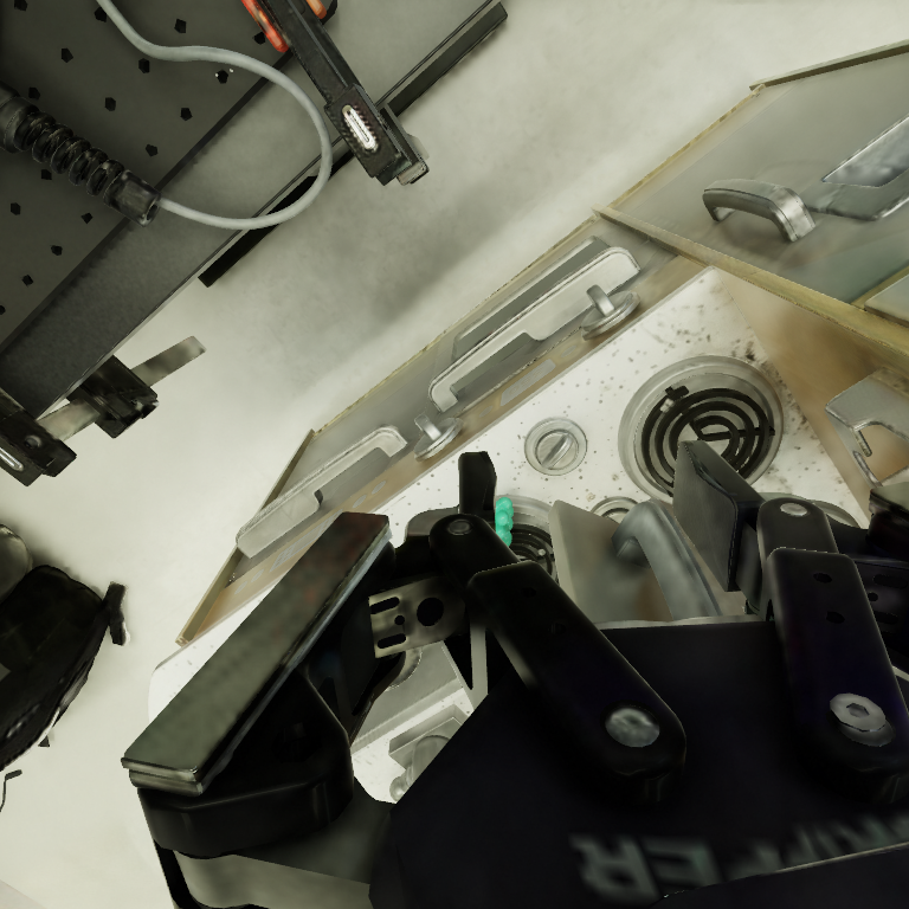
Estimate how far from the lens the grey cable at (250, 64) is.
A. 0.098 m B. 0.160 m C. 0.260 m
C
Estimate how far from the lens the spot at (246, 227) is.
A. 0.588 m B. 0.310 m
B
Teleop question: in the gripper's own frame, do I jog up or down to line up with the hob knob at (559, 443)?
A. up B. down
B
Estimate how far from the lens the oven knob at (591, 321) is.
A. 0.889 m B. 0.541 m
B
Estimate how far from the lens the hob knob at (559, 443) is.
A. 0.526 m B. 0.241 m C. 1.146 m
A
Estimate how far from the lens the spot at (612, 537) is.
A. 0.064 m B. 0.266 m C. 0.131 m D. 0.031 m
B
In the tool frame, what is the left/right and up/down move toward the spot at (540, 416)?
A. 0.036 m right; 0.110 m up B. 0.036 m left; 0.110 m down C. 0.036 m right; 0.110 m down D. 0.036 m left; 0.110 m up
C
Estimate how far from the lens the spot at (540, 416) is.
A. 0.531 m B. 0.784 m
A
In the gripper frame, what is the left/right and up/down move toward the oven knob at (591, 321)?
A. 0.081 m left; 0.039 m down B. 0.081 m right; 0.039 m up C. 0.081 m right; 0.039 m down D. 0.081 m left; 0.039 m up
C
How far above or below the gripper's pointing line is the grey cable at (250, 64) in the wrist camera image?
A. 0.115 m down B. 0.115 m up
B
